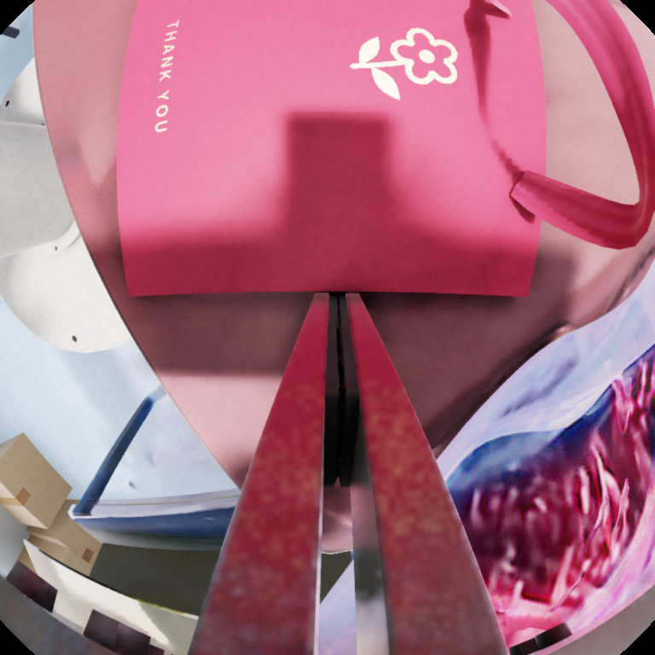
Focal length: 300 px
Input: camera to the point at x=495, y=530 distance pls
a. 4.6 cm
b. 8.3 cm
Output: b. 8.3 cm
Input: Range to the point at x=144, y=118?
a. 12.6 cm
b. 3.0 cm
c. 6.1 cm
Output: c. 6.1 cm
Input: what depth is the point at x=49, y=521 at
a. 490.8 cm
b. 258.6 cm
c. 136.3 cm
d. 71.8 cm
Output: d. 71.8 cm
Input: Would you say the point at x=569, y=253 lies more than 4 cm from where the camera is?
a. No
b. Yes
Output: b. Yes
